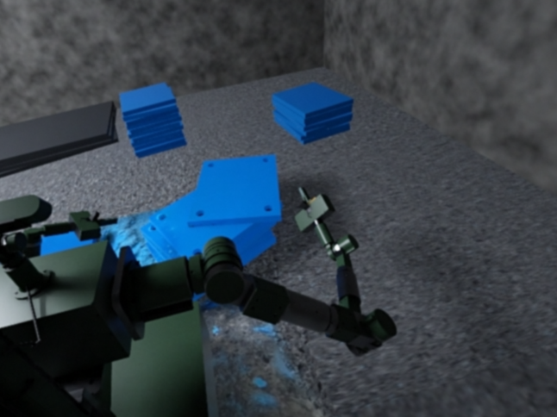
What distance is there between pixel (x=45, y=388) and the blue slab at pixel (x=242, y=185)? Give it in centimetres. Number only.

110.9

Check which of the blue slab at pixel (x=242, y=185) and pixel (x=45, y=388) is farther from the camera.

blue slab at pixel (x=242, y=185)

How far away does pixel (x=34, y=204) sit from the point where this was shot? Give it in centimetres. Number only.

49.1

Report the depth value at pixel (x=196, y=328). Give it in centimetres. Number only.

95.5

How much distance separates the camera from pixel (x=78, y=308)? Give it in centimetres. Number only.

52.5

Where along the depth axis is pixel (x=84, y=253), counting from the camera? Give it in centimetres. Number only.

61.4

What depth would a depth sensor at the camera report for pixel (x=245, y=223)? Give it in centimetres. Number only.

133.7

